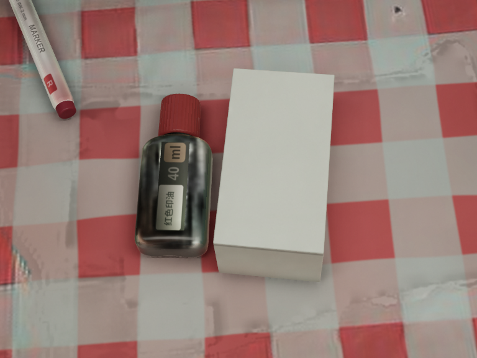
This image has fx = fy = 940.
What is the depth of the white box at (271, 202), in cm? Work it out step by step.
Physical span: about 12.7 cm
Edges: (266, 277), (280, 71)
Span in pixels = sqrt((280 - 266)^2 + (277 - 71)^2) = 206 px
Depth = focal length * physical span / span in pixels = 940 * 12.7 / 206 = 58.0 cm
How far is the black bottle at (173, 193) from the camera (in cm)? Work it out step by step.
Physical span: about 8.0 cm
Edges: (170, 256), (177, 132)
Span in pixels = sqrt((177 - 170)^2 + (256 - 132)^2) = 124 px
Depth = focal length * physical span / span in pixels = 940 * 8.0 / 124 = 60.6 cm
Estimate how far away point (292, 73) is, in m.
0.582
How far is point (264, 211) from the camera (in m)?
0.546
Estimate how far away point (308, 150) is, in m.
0.561
